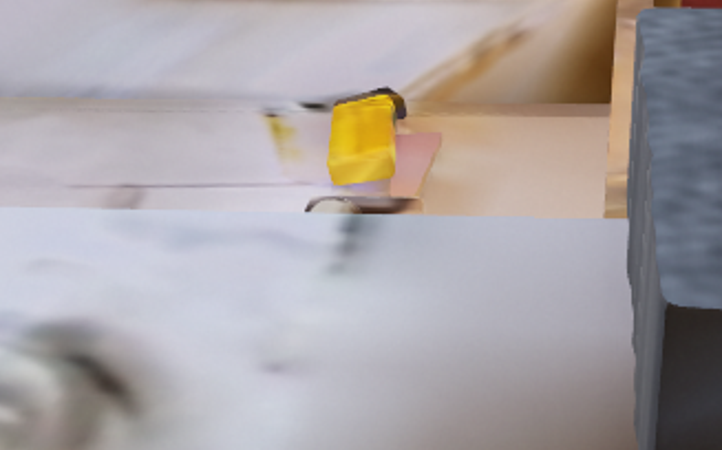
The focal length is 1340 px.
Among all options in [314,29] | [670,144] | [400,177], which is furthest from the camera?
[314,29]

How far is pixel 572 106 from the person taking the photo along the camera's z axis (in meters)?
0.600

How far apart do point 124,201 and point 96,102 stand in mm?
114

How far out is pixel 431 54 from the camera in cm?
60.5

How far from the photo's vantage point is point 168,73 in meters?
0.635

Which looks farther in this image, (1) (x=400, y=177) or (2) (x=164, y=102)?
(2) (x=164, y=102)

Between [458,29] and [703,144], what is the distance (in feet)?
1.146

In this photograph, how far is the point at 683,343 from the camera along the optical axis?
218mm

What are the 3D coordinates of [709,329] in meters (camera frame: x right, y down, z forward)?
(0.056, 0.017, 0.216)

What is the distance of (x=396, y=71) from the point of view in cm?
61.2

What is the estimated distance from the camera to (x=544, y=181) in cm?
53.6

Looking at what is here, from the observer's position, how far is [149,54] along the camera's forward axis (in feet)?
2.072

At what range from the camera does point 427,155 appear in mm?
555

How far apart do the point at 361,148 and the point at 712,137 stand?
29.4cm

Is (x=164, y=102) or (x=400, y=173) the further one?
(x=164, y=102)

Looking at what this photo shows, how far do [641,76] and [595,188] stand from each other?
250 millimetres

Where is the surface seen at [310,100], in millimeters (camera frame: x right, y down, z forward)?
(-24, -59, 627)

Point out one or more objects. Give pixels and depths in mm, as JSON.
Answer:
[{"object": "yellow block", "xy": [369, 131], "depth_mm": 557}]
